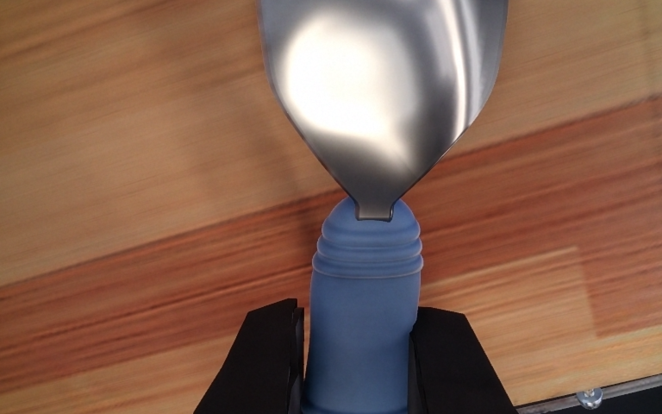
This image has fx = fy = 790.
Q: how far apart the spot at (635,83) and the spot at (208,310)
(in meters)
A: 0.100 m.
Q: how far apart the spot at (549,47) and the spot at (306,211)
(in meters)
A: 0.056 m.
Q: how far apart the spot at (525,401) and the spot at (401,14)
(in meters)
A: 0.126 m.
